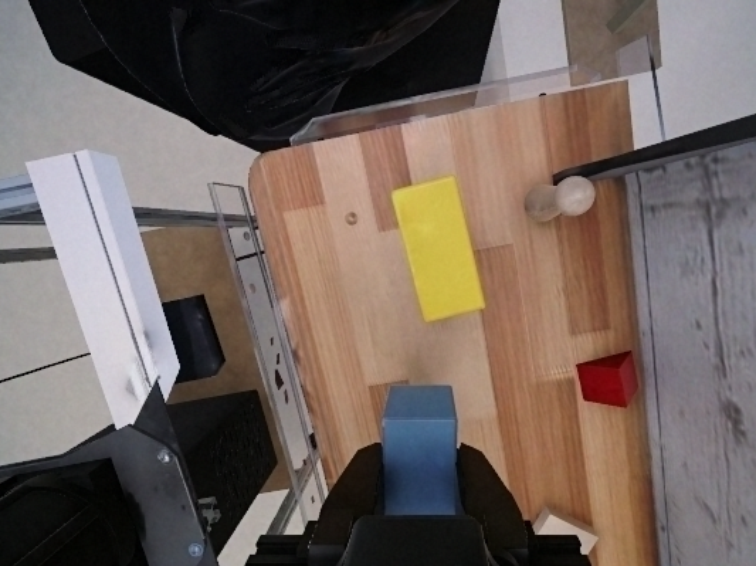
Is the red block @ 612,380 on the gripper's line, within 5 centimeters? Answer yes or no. no
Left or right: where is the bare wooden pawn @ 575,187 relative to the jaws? right
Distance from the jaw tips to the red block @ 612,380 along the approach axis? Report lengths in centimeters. 8.6 centimeters
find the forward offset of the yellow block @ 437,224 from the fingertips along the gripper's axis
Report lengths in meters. 0.018 meters
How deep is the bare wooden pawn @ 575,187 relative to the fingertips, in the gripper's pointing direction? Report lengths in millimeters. 43 millimeters
